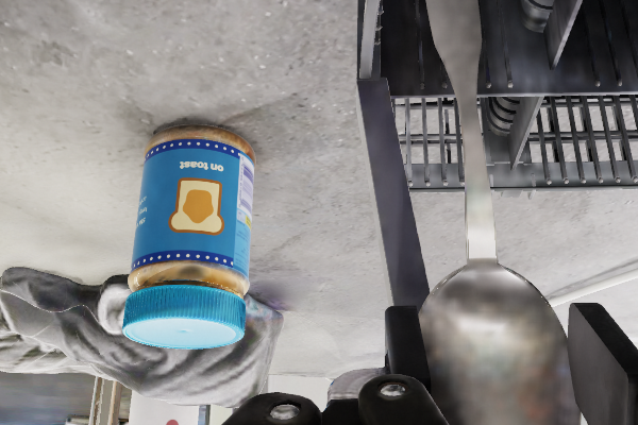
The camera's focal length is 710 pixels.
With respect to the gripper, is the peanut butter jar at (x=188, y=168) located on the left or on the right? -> I'm going with left.
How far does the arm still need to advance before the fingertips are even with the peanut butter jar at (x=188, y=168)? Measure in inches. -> 10.9 inches.
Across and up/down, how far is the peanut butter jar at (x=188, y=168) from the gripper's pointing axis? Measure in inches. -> It's 5.4 inches left and 0.7 inches down.
